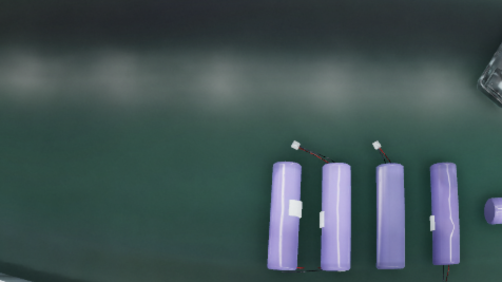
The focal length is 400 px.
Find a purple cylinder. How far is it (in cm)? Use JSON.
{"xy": [290, 206], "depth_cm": 23.6}
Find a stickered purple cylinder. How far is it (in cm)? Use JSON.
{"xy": [449, 221], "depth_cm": 23.3}
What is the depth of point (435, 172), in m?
0.250
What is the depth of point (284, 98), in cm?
28.4
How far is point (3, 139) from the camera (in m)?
0.268
